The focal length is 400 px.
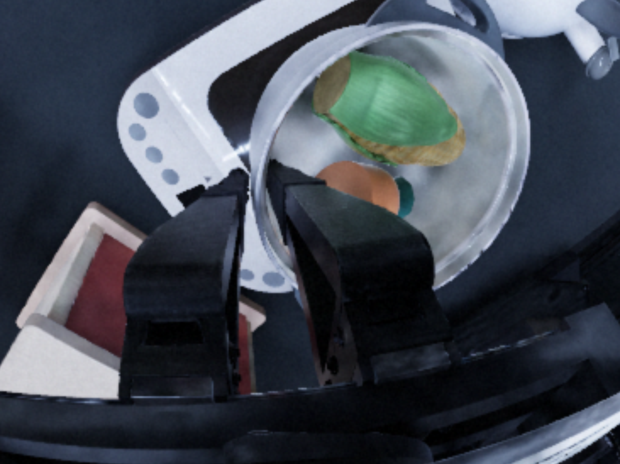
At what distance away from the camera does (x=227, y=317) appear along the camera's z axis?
11.0 centimetres

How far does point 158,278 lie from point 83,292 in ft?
0.47

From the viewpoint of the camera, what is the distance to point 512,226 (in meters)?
0.29

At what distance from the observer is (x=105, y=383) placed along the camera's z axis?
162mm

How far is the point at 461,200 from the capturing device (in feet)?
0.62

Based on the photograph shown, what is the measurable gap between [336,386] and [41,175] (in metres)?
0.23

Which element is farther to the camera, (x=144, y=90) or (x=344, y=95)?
(x=144, y=90)

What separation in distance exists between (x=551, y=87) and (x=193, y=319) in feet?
0.90

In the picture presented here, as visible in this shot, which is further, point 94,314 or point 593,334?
point 94,314

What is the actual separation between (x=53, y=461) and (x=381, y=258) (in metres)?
0.08

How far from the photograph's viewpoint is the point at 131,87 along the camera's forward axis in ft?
0.55

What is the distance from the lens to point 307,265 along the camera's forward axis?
0.392 ft

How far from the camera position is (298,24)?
0.16 metres

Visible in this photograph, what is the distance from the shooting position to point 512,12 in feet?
0.52

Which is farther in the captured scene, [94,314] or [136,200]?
[136,200]

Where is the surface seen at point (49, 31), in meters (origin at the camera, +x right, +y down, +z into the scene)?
(-0.138, -0.106, 0.165)

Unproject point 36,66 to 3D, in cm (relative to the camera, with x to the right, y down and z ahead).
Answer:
(-15.0, -9.0, 17.3)

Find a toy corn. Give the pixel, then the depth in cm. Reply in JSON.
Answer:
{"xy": [397, 124], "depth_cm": 14.0}
